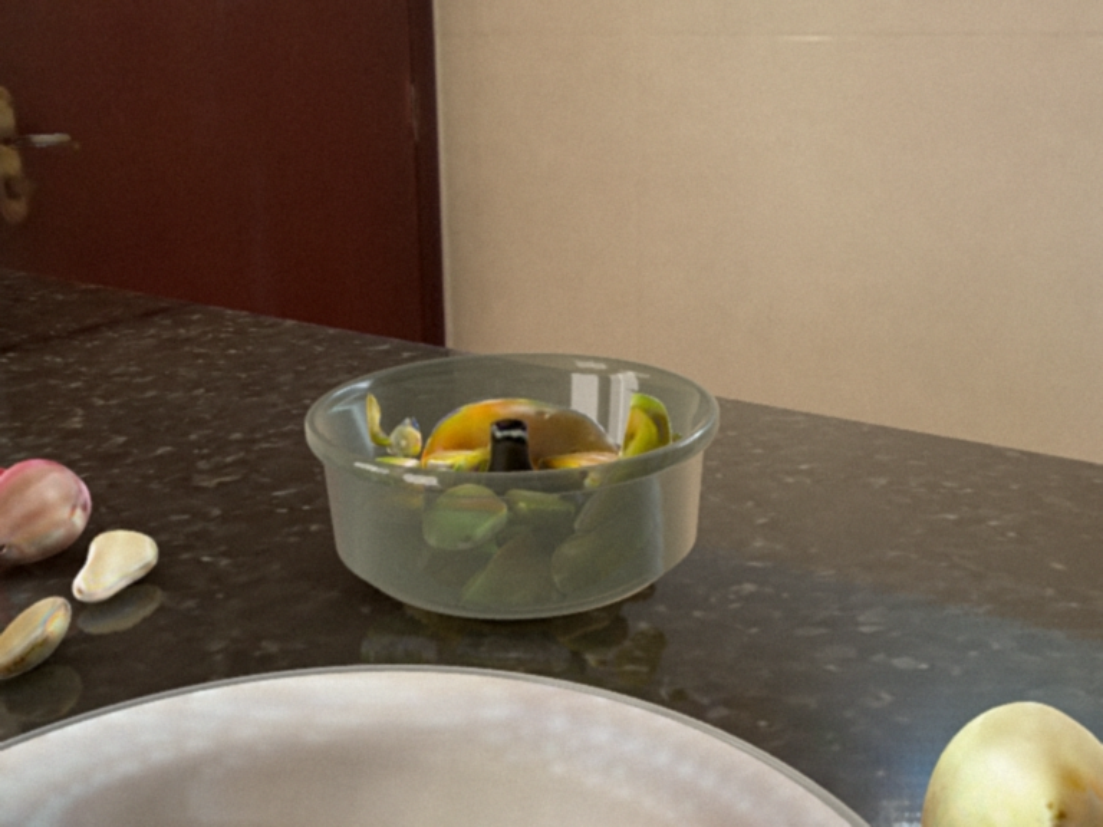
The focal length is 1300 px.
(1) Estimate the physical length of the peeled cream garlic clove at (x=99, y=582) from the picture.
Solution: Around 0.031 metres, longest side.
(2) Depth estimate for the large pink garlic clove at (x=48, y=524), please.
Solution: The camera is 0.439 metres from the large pink garlic clove at (x=48, y=524).
(3) Distance of the peeled cream garlic clove at (x=99, y=582) from the lens?
Solution: Looks like 0.417 metres.
